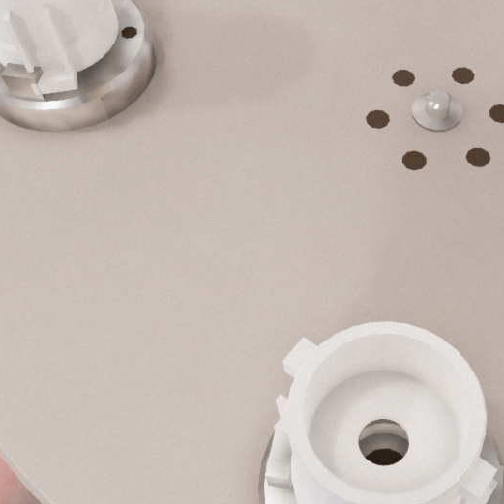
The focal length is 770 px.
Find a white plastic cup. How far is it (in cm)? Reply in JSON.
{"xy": [420, 400], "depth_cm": 15.3}
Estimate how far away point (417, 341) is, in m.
0.14
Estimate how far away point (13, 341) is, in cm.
20.0
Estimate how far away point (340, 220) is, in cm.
22.2
